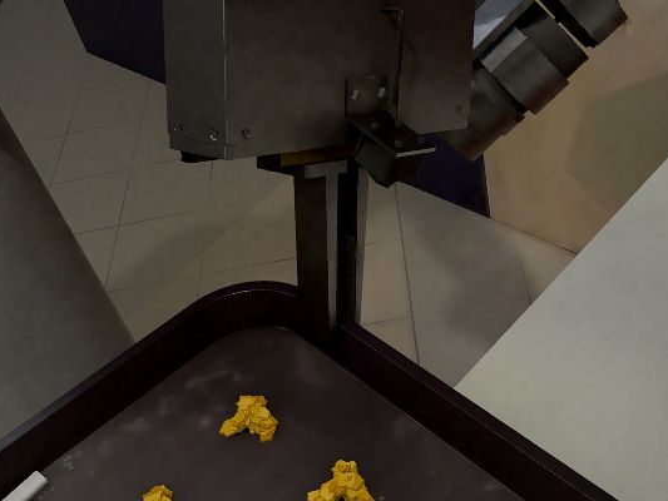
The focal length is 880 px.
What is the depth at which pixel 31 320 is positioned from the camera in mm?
671

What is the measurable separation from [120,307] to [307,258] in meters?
1.325

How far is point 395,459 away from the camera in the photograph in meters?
0.412

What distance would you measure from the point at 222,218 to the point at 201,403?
1.398 meters

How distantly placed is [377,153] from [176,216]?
1513 mm

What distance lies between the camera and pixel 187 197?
6.275 feet

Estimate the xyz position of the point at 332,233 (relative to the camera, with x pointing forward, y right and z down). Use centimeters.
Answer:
(43.5, -0.1, -0.8)

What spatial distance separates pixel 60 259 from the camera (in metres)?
0.687

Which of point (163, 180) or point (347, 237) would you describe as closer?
point (347, 237)

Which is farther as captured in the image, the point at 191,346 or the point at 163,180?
the point at 163,180

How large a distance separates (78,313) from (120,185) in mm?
1332

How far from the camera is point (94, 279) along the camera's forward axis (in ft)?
2.445

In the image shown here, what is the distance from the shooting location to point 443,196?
5.648ft

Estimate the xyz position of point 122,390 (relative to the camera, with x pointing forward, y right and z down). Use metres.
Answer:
(0.457, -0.110, 0.073)

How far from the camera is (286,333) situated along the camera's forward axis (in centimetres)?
48.1

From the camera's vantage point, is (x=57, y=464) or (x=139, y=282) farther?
(x=139, y=282)

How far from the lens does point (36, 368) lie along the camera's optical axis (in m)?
0.694
